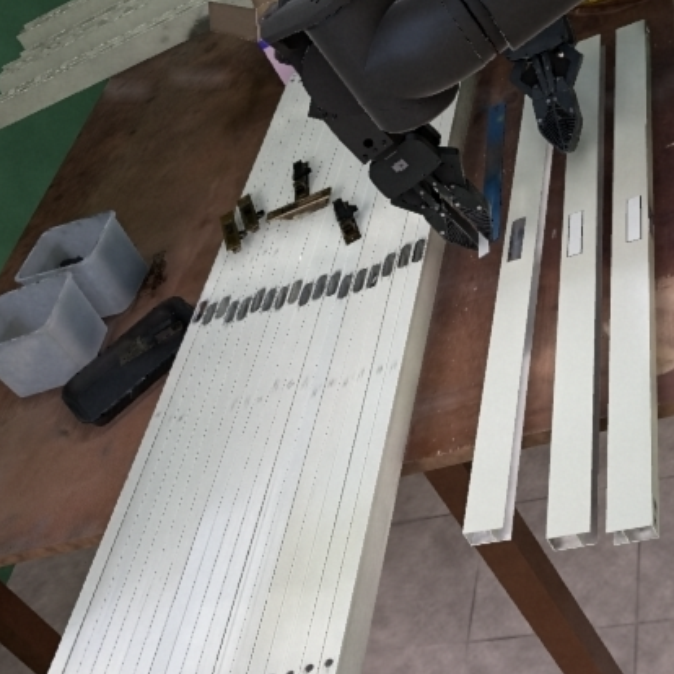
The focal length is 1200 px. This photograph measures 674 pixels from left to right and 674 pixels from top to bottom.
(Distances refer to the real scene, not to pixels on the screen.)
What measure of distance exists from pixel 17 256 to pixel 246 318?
0.786m

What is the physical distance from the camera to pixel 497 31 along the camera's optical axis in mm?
885

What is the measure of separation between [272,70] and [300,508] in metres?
1.164

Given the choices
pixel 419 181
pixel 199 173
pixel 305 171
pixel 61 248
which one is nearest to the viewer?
pixel 419 181

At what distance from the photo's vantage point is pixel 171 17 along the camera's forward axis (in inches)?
98.80

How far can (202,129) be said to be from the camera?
84.24 inches

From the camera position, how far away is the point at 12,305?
1784 mm

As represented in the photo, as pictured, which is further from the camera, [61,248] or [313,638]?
[61,248]

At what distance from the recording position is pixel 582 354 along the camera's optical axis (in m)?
1.205

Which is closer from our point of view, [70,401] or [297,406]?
[297,406]

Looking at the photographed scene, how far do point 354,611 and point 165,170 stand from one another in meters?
1.185

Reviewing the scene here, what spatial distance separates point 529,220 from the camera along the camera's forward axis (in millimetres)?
1412

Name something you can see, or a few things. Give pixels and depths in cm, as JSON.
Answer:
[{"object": "long white aluminium profile", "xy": [188, 538], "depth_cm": 126.9}, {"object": "black tray", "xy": [101, 383], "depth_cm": 166.9}, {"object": "translucent parts bin", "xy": [62, 300], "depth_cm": 168.2}, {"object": "white metal profile", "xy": [515, 290], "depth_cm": 133.1}]

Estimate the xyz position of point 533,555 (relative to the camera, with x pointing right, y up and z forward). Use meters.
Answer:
(0.244, -0.272, 1.492)

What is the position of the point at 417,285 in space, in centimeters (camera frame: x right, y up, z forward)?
(9.3, 5.9, 139.2)

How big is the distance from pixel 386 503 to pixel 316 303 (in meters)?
0.353

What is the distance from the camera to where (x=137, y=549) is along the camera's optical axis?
1.298 meters

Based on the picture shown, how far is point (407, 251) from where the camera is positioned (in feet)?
4.883
